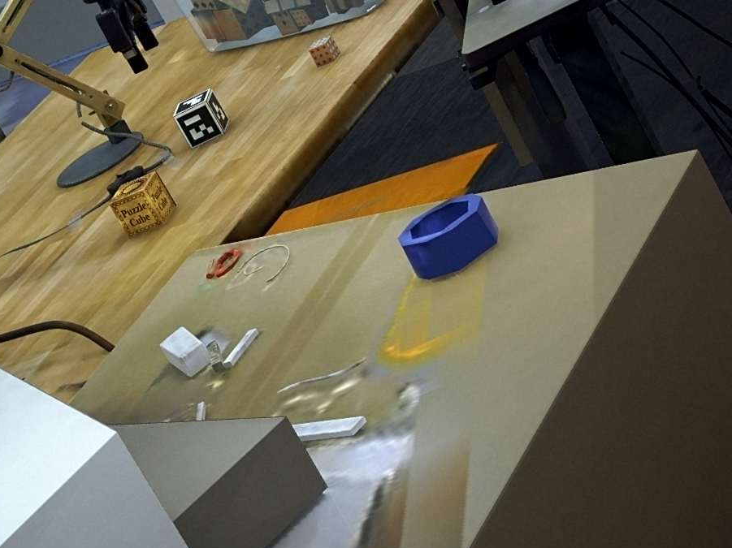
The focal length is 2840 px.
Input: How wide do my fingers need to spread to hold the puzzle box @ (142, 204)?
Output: 0.3 ft
